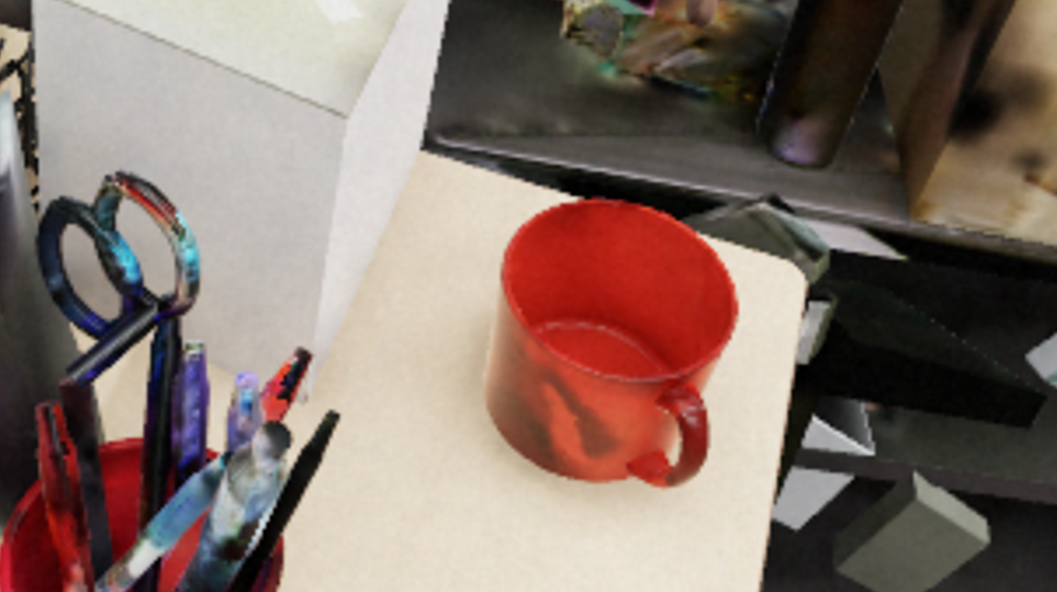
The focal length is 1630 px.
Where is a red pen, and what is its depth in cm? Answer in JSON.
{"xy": [64, 523], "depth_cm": 49.7}
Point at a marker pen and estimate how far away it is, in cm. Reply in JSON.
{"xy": [197, 586], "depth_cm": 49.5}
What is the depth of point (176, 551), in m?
0.516
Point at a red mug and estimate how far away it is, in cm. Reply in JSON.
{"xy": [593, 292], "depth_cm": 67.7}
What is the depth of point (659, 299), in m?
0.668
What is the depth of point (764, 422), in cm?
68.3
